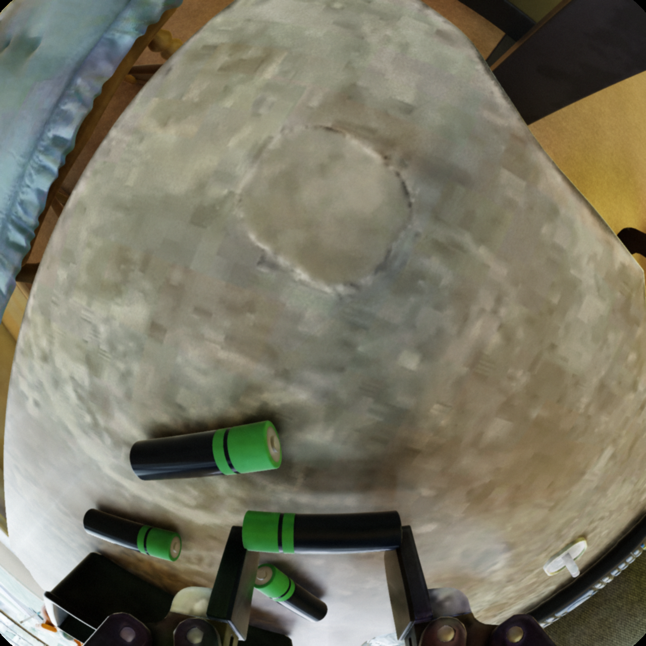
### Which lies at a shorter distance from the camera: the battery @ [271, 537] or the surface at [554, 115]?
The battery @ [271, 537].

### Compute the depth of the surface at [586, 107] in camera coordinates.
Around 510 millimeters.

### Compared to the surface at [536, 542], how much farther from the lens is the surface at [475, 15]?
Around 346 millimeters.

